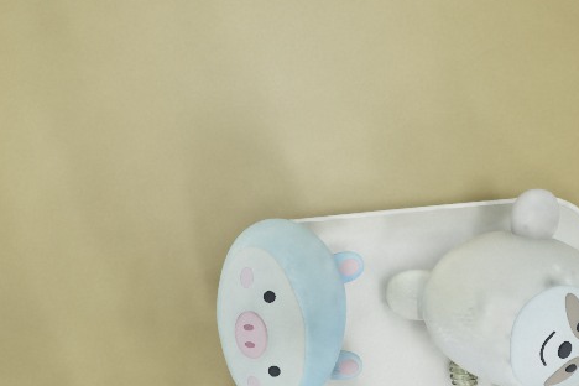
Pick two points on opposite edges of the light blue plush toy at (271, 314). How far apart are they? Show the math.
Physical span ≈ 6.9 cm
Edges: (216, 314), (346, 315)
Apparent span = √((346 − 216)² + (315 − 314)²) = 130 px
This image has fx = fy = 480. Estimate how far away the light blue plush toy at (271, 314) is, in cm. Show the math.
Distance = focal length × physical span ÷ apparent span = 480 × 6.9 ÷ 130 = 25.5 cm
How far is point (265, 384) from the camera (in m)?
0.250
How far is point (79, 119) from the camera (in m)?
0.308
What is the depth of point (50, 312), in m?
0.320
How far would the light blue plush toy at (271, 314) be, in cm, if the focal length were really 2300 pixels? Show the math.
Distance = focal length × physical span ÷ apparent span = 2300 × 6.9 ÷ 130 = 122.1 cm
